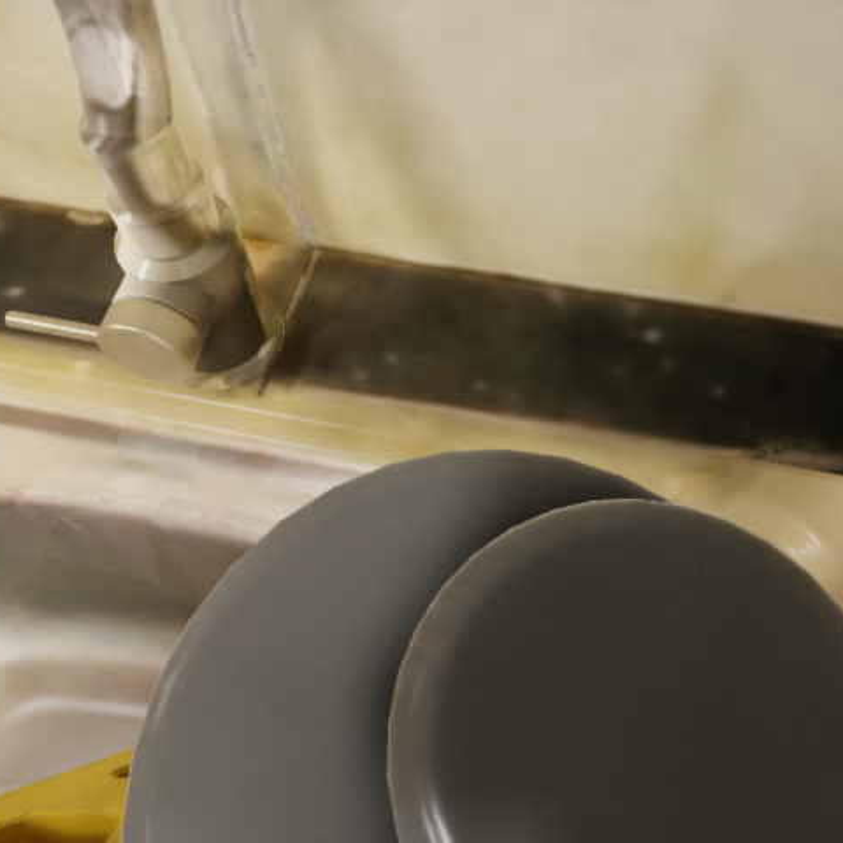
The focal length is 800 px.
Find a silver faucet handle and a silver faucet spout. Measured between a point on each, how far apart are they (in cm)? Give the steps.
Silver faucet handle: at (132, 331), depth ≈ 25.6 cm
Silver faucet spout: at (115, 93), depth ≈ 22.2 cm
Difference in the image plane ≈ 6.3 cm
Depth difference = 25.6 − 22.2 = 3.4 cm
Straight-line distance = √(difference in the image plane² + depth difference²) = √(6.3² + 3.4²) = 7.2 cm
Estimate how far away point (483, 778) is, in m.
0.025
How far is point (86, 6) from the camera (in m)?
0.206
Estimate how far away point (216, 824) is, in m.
0.033
